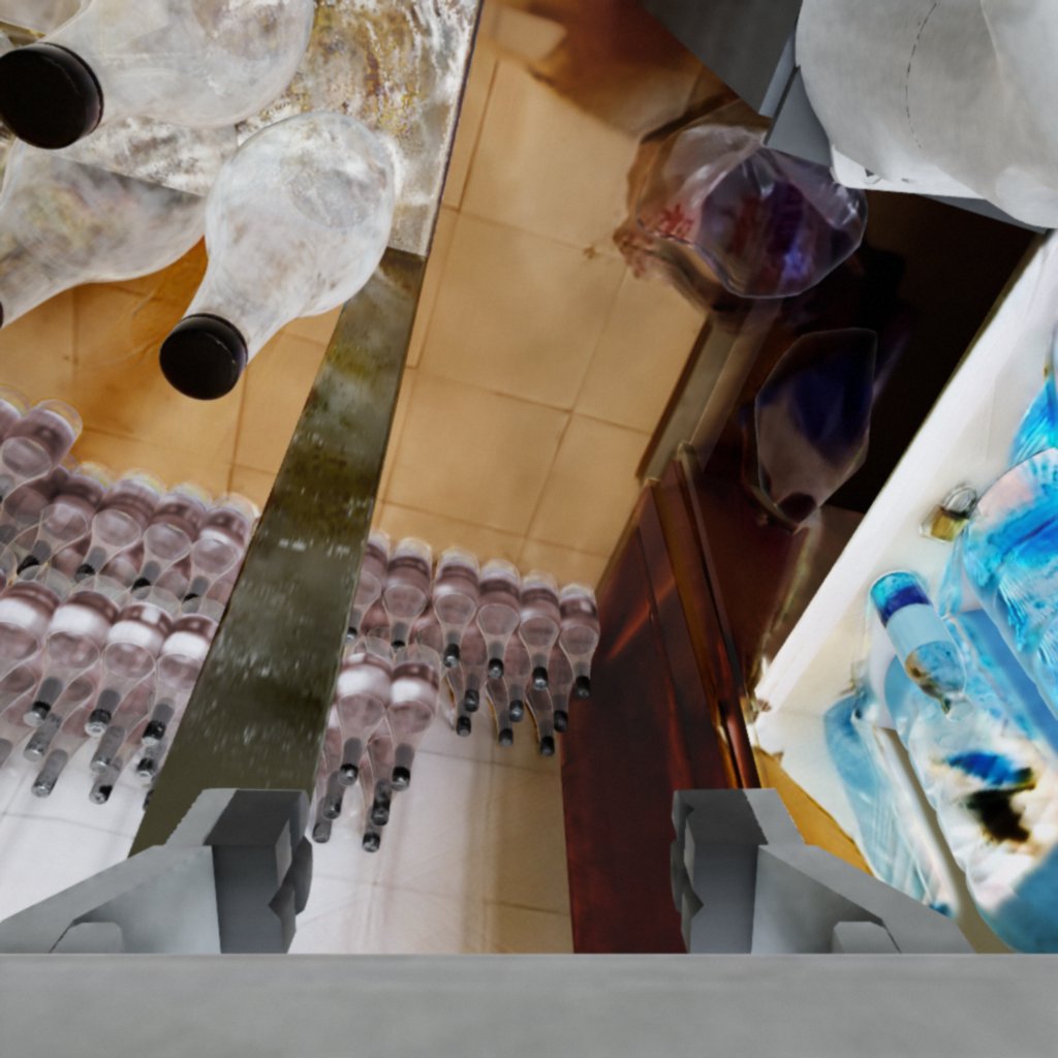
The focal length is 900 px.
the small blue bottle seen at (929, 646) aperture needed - 6.1 cm
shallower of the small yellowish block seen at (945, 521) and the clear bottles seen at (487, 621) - the small yellowish block
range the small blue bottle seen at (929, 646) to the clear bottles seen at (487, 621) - 100.4 cm
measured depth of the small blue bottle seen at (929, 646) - 98.4 cm
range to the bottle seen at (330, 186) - 44.6 cm
